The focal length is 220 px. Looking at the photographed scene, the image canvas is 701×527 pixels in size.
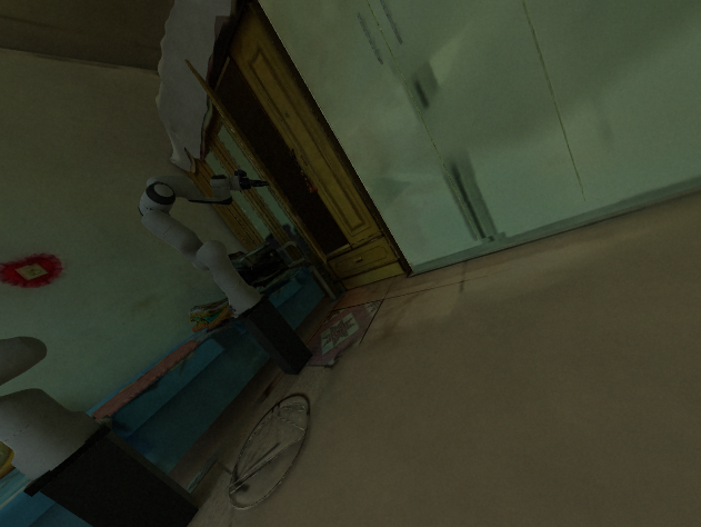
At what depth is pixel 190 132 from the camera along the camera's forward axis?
1.756 meters

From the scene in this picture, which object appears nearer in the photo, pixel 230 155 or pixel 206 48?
pixel 206 48

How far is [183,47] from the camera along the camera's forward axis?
4.646 ft

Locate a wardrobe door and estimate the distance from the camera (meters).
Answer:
(307, 149), 1.419 meters

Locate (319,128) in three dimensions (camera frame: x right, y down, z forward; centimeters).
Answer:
(-18.6, -80.7, 131.9)

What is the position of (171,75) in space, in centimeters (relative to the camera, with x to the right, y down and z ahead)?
(-128.5, -134.4, 158.4)

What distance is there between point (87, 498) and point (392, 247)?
1.602 metres

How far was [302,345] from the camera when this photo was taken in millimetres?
1263

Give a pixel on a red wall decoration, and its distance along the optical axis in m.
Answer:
(39, 270), 1.348 m

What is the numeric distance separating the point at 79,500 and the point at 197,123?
2083 mm

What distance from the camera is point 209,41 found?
1.330 m

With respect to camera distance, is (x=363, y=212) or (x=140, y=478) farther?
(x=363, y=212)

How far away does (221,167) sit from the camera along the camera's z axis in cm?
186.0

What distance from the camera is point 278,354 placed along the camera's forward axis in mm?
1168

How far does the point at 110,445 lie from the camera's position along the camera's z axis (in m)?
0.693

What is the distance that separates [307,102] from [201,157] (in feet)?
4.013

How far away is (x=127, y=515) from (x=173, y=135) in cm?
234.3

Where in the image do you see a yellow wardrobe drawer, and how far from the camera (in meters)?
(357, 257), 1.685 meters

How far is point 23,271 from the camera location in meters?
1.308

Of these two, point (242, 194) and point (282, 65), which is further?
point (242, 194)
